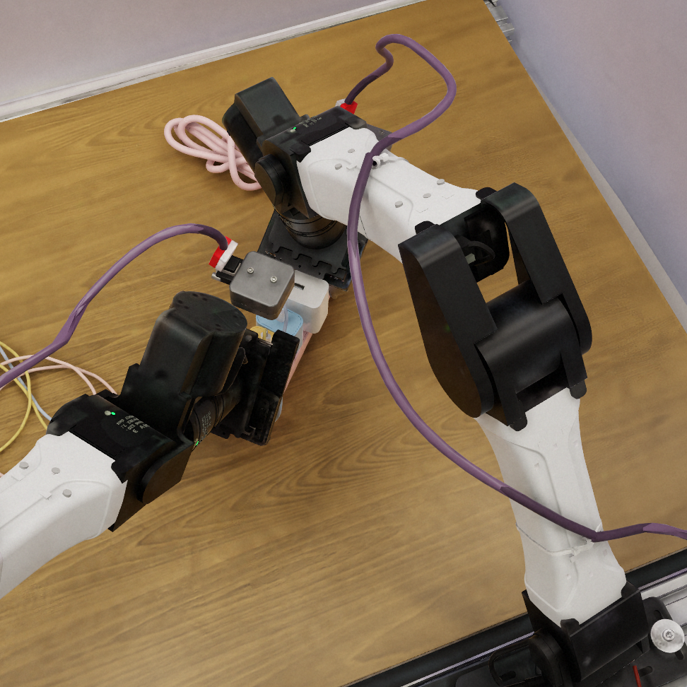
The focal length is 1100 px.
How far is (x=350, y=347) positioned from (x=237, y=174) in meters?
0.220

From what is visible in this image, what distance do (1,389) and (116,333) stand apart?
0.123m

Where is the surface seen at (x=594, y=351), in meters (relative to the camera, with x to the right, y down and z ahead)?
(0.252, 0.008, 1.105)

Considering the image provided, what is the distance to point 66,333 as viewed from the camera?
2.561 ft

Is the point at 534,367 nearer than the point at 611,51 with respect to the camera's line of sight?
Yes

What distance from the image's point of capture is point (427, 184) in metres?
0.743

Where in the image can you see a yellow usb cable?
[27,392]

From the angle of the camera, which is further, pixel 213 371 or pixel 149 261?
pixel 149 261

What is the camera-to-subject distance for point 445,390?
744 mm

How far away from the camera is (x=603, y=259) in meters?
1.155

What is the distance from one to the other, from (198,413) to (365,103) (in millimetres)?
557

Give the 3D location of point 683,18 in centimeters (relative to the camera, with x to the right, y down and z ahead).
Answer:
(31.2, -29.7, 100.9)

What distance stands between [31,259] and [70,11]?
0.868ft

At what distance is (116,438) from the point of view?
73.2cm

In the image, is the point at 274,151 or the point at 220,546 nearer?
the point at 274,151

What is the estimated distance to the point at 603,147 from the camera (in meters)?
1.235

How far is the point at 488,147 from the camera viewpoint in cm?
121.9

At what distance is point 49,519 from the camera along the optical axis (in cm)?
65.9
